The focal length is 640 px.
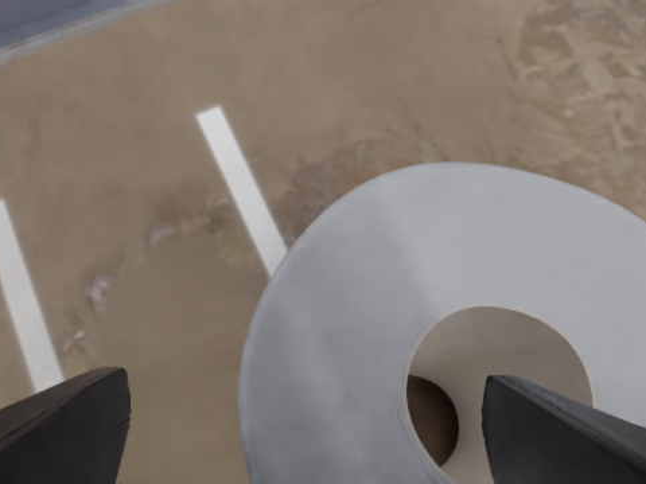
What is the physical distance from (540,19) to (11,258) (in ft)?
0.860

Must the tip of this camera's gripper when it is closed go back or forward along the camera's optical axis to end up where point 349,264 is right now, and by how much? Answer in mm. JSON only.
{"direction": "forward", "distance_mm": 27}

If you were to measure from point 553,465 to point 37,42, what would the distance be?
294 millimetres

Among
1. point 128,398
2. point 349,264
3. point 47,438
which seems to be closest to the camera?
point 47,438

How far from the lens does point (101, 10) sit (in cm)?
35.1

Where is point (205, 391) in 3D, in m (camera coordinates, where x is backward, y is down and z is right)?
(-0.248, 0.058, -0.046)

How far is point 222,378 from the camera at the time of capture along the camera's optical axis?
9.84 inches

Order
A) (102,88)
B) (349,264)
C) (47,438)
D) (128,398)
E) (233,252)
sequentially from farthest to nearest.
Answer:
(102,88) > (233,252) > (349,264) > (128,398) > (47,438)

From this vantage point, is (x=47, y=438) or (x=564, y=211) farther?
(x=564, y=211)

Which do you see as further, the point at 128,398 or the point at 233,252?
the point at 233,252

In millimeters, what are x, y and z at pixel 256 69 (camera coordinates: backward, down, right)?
(-295, -80, -31)

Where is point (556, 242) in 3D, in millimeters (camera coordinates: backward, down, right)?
(-144, 0, 52)

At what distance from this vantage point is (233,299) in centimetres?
26.0

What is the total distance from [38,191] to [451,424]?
0.641 feet

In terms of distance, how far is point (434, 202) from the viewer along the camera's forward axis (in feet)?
0.481

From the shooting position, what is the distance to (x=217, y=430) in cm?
24.4

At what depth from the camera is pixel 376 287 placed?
0.140m

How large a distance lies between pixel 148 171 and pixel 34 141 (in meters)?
0.053

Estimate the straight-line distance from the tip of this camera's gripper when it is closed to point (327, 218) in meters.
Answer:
0.040

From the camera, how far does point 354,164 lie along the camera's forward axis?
28.1 centimetres

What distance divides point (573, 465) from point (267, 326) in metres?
0.072

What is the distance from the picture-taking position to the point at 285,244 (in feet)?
0.881

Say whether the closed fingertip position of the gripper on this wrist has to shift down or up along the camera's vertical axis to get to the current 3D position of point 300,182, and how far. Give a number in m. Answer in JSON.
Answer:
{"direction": "up", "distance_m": 0.047}

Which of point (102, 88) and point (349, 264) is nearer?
point (349, 264)

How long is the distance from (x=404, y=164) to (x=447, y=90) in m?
0.043

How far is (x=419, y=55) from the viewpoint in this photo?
30.0 cm

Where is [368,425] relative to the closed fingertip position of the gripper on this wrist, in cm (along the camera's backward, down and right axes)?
(-1.6, 1.6, 1.1)
